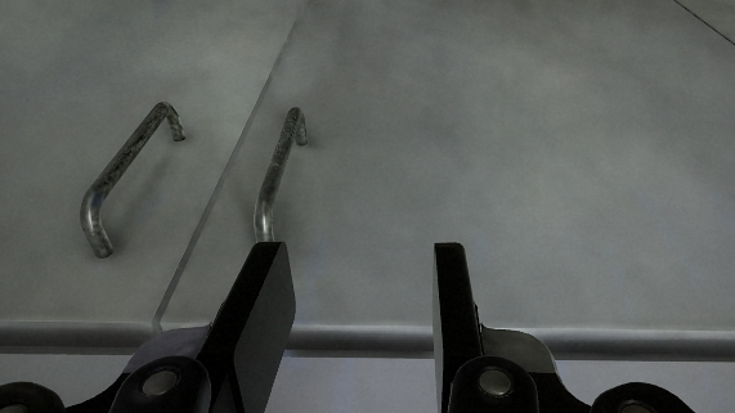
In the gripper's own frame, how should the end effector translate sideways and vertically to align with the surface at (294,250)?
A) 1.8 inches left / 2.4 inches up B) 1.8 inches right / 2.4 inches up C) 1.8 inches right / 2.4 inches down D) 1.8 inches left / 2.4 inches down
D
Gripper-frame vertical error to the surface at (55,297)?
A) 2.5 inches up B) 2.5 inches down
B
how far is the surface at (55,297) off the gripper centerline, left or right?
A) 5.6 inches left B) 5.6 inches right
A
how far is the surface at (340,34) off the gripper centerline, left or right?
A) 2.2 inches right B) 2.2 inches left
B
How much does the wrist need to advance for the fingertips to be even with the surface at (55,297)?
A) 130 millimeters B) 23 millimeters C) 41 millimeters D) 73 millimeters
D
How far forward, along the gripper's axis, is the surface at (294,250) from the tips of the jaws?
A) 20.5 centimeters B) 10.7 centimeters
B
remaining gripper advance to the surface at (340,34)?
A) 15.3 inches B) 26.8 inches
A
